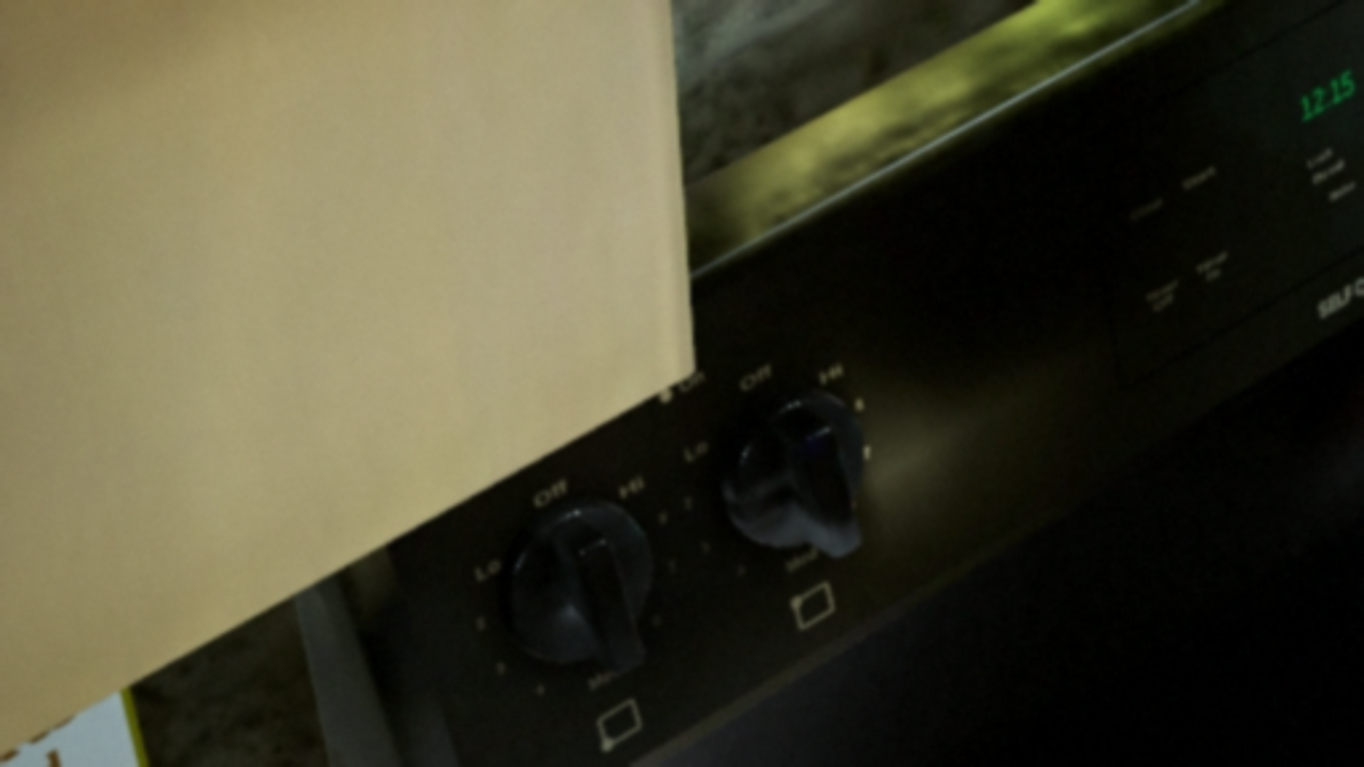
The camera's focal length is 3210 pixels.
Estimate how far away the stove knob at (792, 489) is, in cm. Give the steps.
Real span ≈ 4.7 cm
Endpoints: (789, 545), (798, 389)
Apparent span = √((798 - 789)² + (545 - 389)²) = 156 px
Depth = focal length × real span / apparent span = 3210 × 4.7 / 156 = 96.7 cm
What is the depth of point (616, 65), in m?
0.472
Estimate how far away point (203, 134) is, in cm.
43.0
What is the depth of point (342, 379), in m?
0.475
